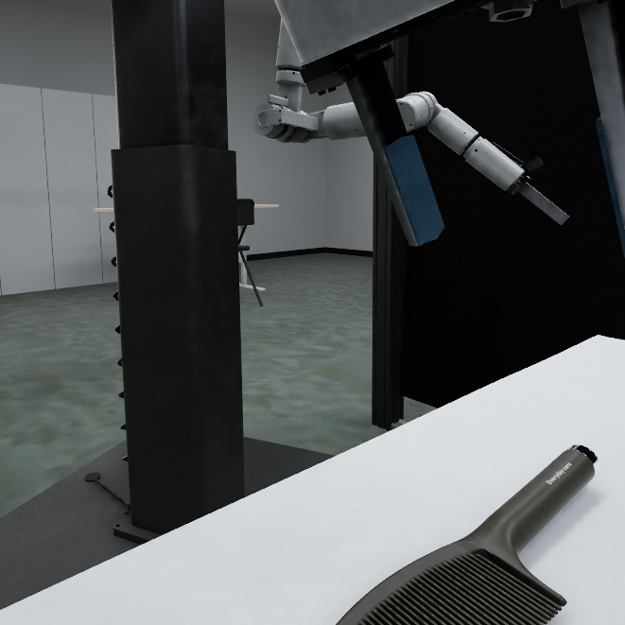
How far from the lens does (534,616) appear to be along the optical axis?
21.8 centimetres

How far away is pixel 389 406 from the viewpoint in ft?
5.978

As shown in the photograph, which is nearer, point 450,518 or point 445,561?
point 445,561

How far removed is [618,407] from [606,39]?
35.1cm

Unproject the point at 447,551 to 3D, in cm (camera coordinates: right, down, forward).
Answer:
(5.8, 10.4, 24.5)

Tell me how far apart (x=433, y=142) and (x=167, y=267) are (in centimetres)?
117.6

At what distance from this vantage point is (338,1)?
19.5 cm

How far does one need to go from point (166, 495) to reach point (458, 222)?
1198 millimetres

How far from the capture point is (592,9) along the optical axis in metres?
0.149

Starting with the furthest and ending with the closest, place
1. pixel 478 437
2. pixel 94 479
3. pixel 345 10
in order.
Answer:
pixel 94 479 > pixel 478 437 > pixel 345 10

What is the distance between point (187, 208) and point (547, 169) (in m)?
1.109

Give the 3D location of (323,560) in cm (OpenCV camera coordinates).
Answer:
(0.4, 11.3, 25.3)

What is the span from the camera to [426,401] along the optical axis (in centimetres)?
177.4

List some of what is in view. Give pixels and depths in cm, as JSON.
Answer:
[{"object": "dark brown comb", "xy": [468, 611], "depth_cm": 21.7}]

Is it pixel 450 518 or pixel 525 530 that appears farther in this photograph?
pixel 450 518

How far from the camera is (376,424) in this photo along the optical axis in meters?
1.887

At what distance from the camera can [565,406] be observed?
1.414 ft

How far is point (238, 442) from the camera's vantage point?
850 millimetres
